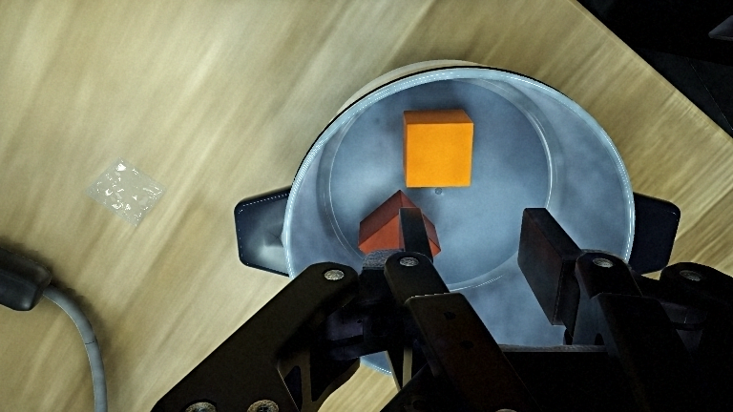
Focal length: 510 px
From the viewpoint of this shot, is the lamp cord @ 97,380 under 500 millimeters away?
Yep
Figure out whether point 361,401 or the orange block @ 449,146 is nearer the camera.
orange block @ 449,146
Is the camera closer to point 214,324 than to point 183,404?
Nope
